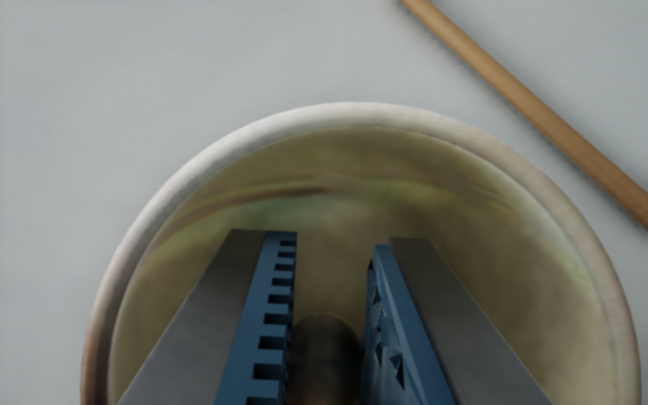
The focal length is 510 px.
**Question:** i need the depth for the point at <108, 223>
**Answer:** 11.9cm.

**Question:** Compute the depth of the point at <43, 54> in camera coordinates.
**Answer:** 12.3cm.

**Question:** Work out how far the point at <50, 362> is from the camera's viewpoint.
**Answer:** 11.6cm.

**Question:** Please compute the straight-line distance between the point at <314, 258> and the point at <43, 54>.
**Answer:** 8.2cm.

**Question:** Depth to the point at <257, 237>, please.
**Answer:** 6.6cm.

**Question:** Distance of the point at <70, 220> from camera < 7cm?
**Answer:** No.

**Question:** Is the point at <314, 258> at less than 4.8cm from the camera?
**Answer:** No.

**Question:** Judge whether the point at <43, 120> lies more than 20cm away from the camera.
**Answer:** No.

